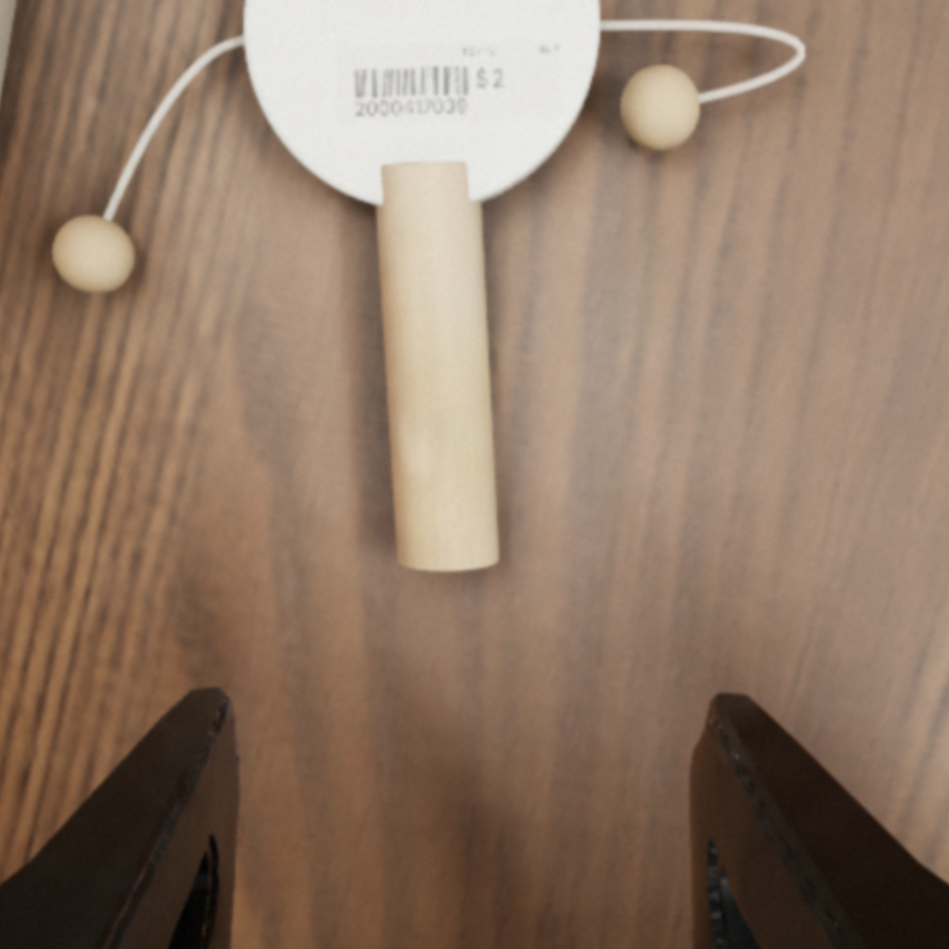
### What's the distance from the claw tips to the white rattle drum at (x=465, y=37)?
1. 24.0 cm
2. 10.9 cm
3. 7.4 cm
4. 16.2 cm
2. 10.9 cm

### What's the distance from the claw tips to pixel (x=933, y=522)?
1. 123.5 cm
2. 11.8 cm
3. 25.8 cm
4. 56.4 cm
2. 11.8 cm

